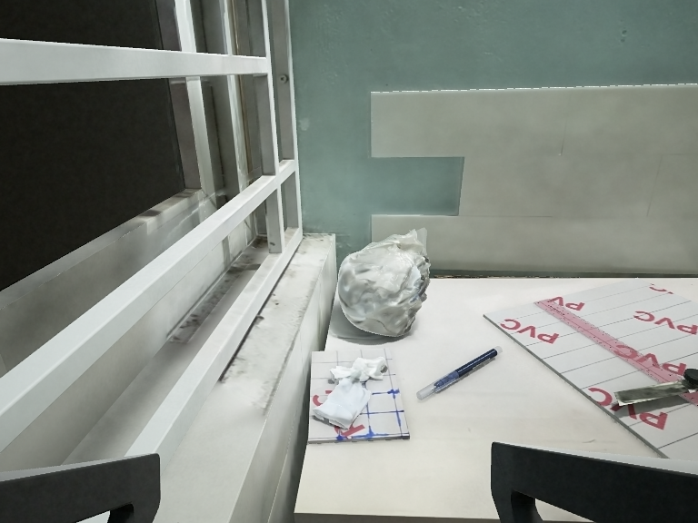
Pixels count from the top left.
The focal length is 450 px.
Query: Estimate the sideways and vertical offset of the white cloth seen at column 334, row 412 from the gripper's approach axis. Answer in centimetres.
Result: left: 0.9 and down: 11.2
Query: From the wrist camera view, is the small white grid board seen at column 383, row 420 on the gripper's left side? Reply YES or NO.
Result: NO
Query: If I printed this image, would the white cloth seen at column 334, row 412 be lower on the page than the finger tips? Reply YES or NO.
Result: NO
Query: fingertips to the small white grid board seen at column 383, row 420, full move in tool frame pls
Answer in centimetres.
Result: right: 4.2, down: 12.1 and forward: 33.4
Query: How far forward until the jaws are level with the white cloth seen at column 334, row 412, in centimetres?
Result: 33.3
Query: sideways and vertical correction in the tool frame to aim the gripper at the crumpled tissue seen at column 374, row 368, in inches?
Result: right: 1.4 and down: 3.3
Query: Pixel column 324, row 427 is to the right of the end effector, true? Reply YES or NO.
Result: NO
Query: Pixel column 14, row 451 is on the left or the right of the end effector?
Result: left
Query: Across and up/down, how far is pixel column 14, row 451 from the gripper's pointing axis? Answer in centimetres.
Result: left: 21.9 and down: 7.8
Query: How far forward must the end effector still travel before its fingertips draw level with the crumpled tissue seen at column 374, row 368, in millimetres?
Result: 398
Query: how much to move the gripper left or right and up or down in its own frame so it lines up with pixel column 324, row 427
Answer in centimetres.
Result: left: 1.9 and down: 12.5
